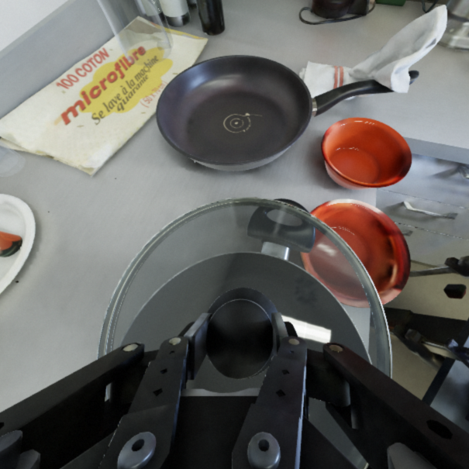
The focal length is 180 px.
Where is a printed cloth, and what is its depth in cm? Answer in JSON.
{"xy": [99, 120], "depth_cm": 42.2}
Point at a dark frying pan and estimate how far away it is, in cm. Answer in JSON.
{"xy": [233, 98], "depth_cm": 44.1}
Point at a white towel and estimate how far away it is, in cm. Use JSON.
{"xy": [406, 46], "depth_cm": 30.5}
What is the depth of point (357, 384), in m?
0.06
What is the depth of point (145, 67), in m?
0.49
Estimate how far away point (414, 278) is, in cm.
116.8
